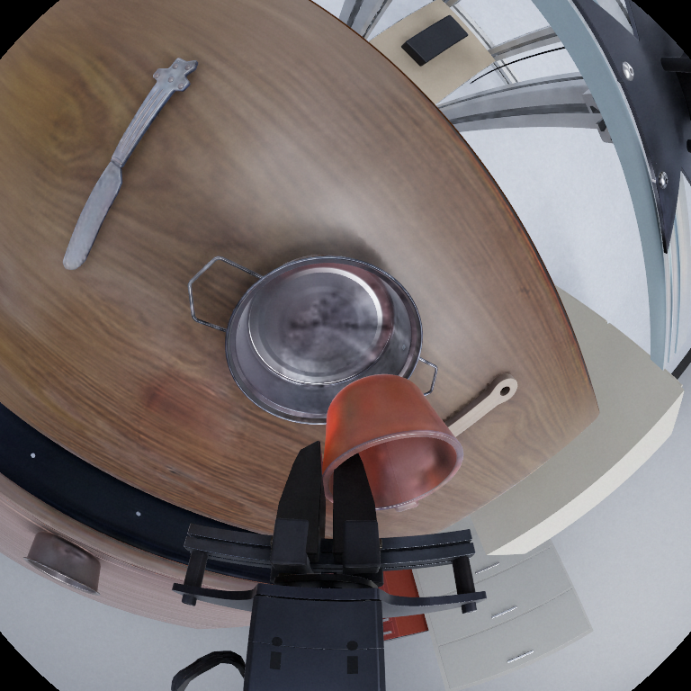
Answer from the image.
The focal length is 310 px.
Question: Find the real distance, not the image one, between the slotted wooden utensil at pixel (485, 404) and the orange-red cup at pixel (418, 459). Reply in plain English.
Answer: Somewhere around 11.5 cm.

Question: For my depth test, please say which of the slotted wooden utensil at pixel (485, 404) and the silver knife at pixel (94, 210) is the farther object. Reply in plain English.
Answer: the slotted wooden utensil

Question: distance from camera to the silver pot at pixel (276, 322)? Reply in plain English.
Answer: Maybe 17.0 cm.

Question: Please identify which of the round metal container at pixel (74, 565) and the orange-red cup at pixel (418, 459) is nearest the camera. Reply in plain English.
Answer: It looks like the orange-red cup is nearer.

Question: Which of these is closer to the viewer: the spot at pixel (135, 483) or the spot at pixel (99, 391)? Reply in plain English.
Answer: The spot at pixel (99, 391), I think.

